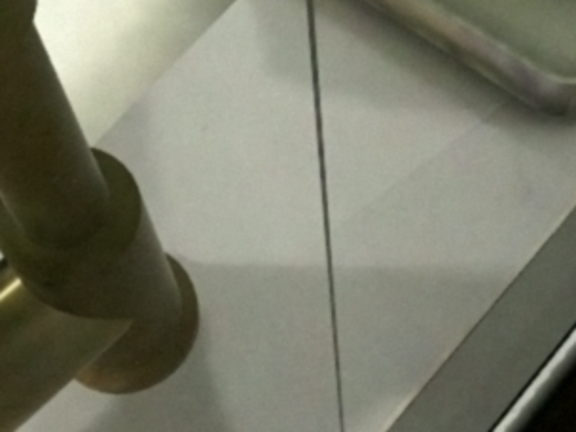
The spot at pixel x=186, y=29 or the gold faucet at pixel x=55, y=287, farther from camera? spot at pixel x=186, y=29
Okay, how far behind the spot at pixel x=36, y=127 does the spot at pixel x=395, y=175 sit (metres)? 0.162
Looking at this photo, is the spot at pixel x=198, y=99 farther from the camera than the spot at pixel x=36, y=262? Yes
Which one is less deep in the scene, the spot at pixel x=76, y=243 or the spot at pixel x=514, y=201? spot at pixel x=76, y=243
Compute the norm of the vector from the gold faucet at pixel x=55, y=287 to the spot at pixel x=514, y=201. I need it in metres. 0.170
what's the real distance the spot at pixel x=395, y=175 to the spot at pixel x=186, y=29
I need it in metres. 0.336
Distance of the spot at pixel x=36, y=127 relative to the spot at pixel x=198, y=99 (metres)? 0.182
